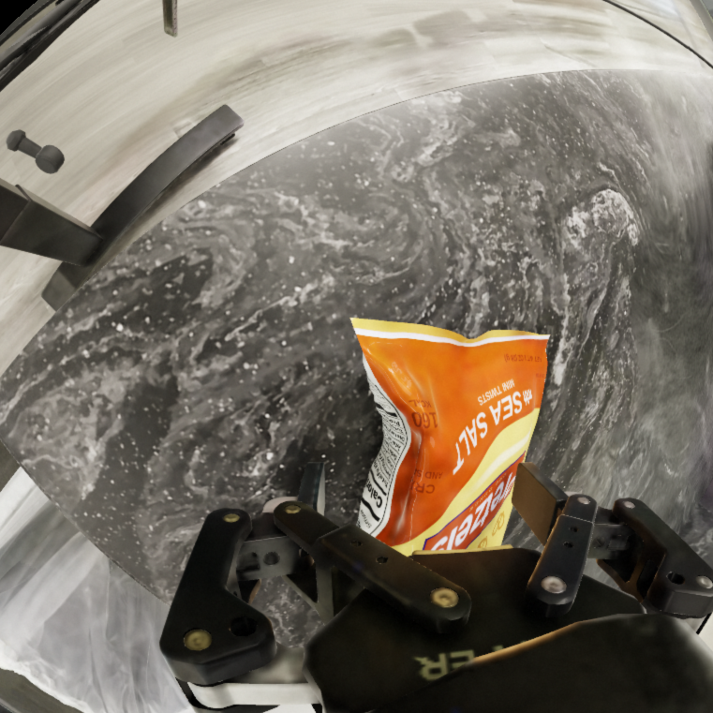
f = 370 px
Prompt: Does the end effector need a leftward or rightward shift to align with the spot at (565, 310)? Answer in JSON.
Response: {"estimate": "right"}

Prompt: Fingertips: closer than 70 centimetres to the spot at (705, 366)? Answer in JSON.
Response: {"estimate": true}

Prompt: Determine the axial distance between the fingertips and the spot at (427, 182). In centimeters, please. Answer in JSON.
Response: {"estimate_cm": 1.0}

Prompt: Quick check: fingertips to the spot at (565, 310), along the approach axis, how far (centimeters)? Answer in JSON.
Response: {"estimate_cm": 4.1}

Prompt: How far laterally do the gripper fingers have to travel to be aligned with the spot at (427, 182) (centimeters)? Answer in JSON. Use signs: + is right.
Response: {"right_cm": 0.4}

